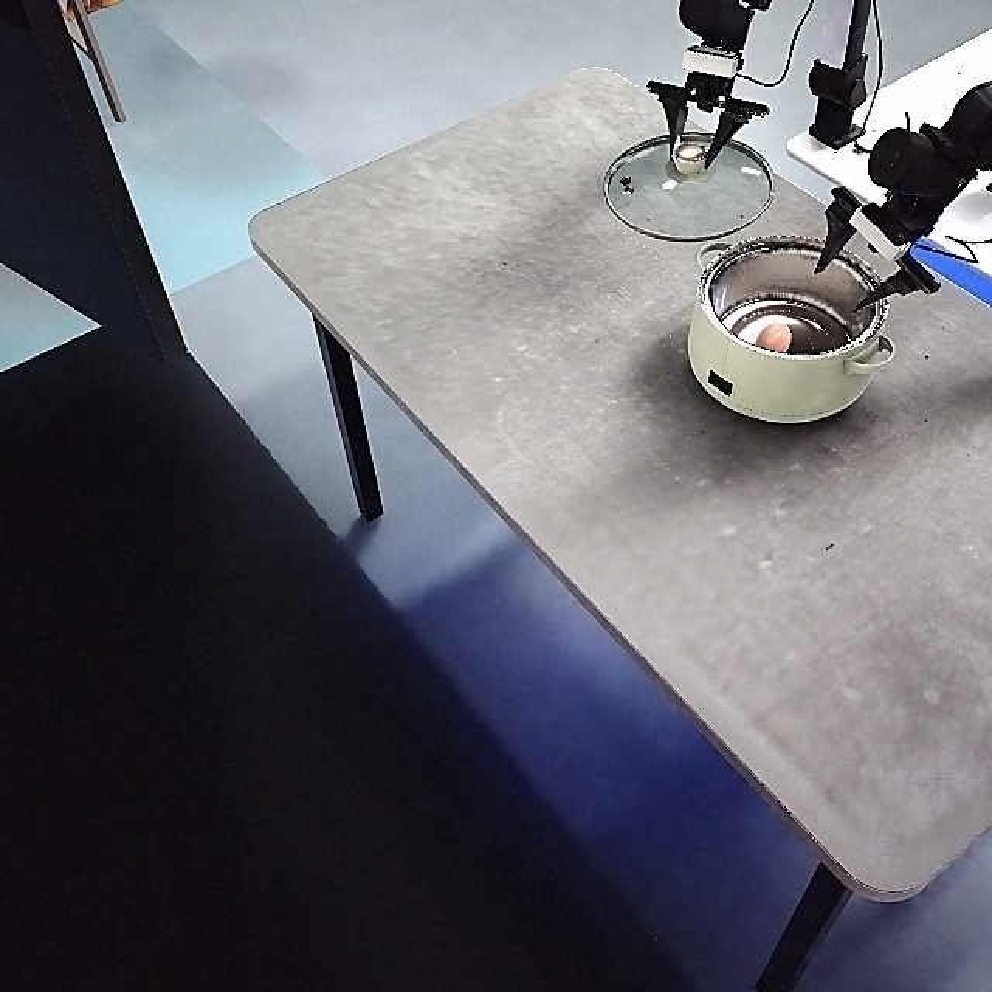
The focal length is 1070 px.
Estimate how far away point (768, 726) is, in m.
1.141
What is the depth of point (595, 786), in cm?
189.9
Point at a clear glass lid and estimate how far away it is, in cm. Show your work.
Pixel: (673, 216)
Opposite edges: (603, 186), (776, 186)
Apparent size = 776 - 603 = 173 px
Real size ≈ 23.7 cm
Distance from the camera = focal length * real size / apparent size = 1070 * 23.7 / 173 = 146.6 cm
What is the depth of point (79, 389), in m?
2.599
